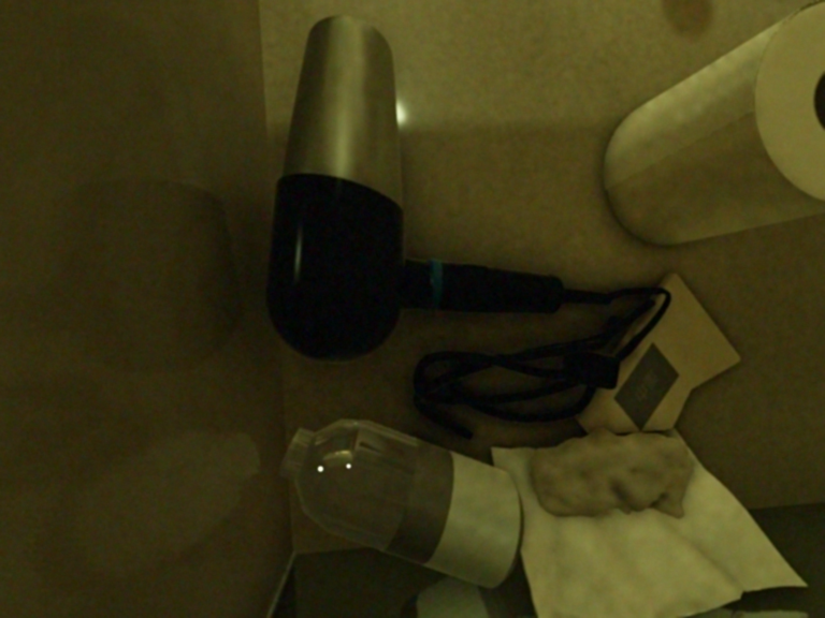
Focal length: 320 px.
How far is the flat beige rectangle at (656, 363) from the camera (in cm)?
24.1
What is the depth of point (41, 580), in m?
0.071
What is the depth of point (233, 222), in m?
0.168
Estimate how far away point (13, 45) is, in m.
0.071
